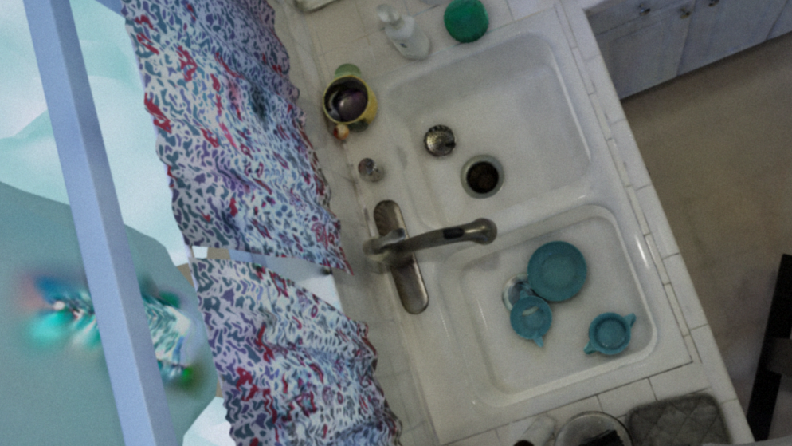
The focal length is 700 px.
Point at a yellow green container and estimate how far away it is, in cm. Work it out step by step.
Pixel: (354, 104)
Edge pixels: (336, 69), (361, 132)
Size in pixels = √((361 - 336)² + (132 - 69)²) = 68 px
Real size ≈ 15.0 cm
Depth = focal length · real size / size in pixels = 700 · 15.0 / 68 = 154.4 cm
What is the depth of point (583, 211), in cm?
160.7
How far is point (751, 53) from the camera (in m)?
2.403
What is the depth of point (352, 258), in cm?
141.7
